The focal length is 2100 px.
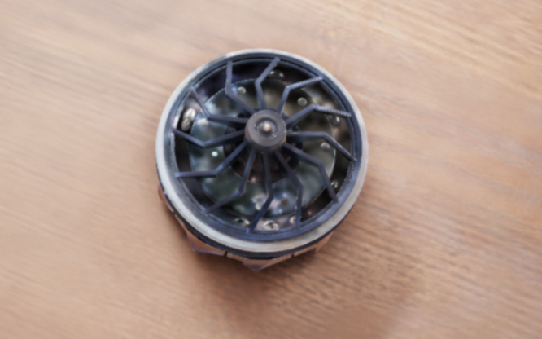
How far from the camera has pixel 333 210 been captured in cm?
50.0

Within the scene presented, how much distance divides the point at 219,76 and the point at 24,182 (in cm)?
5.6

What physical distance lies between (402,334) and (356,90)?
0.065 m

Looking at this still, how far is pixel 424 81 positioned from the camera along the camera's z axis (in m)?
0.540

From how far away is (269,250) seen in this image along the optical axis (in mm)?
498

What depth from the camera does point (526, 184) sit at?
533mm

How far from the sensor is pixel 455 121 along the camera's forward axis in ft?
1.762

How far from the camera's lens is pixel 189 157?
50.5cm

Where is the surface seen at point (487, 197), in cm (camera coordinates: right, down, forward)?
(5.5, 0.7, 53.1)

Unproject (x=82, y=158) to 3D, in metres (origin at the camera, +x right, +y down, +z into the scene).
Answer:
(-0.047, -0.003, 0.526)

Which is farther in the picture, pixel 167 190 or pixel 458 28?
pixel 458 28

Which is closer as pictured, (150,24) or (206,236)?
(206,236)

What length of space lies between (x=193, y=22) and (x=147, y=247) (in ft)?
0.202

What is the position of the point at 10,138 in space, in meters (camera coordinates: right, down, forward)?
(-0.065, -0.008, 0.527)

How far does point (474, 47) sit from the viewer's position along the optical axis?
54.4 cm

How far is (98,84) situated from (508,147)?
0.105 m

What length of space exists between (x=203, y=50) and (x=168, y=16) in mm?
13

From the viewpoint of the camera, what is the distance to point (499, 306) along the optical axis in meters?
0.522

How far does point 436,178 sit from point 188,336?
2.97 inches

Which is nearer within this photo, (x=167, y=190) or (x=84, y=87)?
(x=167, y=190)

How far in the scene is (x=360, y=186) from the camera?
19.84 inches
